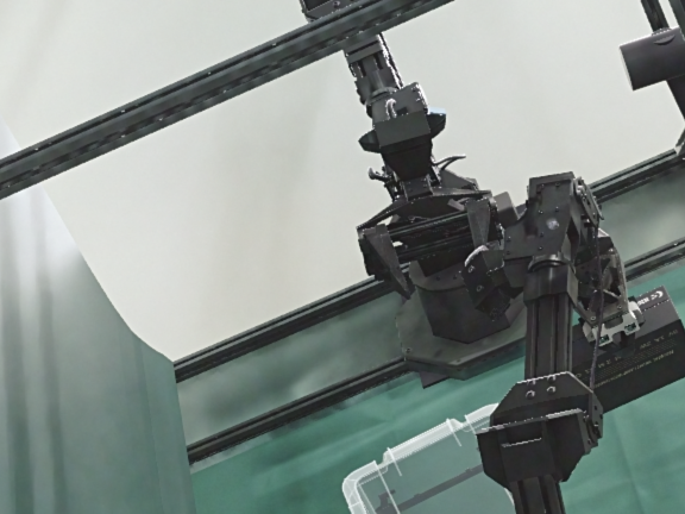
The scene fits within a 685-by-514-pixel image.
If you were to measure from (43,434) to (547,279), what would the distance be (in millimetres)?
540

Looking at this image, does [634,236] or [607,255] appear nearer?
[607,255]

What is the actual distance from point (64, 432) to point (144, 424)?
0.38 m

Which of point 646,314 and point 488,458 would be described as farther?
point 646,314

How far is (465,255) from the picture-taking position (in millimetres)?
3445

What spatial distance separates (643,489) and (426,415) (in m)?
0.34

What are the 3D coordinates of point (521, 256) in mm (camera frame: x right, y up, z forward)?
(171, 1, 2855)

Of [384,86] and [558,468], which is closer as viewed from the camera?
[558,468]

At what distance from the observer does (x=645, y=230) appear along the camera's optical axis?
138.49 inches

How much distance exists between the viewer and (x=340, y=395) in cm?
348.9

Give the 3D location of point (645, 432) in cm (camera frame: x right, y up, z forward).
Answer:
(32.7, -18.9, 322.7)

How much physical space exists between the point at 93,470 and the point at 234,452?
0.39m

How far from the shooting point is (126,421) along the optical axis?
11.115 feet

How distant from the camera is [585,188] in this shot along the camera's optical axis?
292.5 centimetres

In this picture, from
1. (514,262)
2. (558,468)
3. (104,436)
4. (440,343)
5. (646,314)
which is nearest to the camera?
(558,468)

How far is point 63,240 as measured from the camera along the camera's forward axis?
11.413ft

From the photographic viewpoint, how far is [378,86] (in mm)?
3355

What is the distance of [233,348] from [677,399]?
63.3 cm

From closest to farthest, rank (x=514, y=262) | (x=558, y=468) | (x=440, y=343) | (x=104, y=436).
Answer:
(x=558, y=468) → (x=514, y=262) → (x=104, y=436) → (x=440, y=343)

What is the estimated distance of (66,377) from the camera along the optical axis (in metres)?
3.19

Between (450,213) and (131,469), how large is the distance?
1.533ft

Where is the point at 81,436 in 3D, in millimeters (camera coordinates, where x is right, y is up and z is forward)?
(-275, -189, 3146)

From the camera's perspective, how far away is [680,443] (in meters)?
3.19
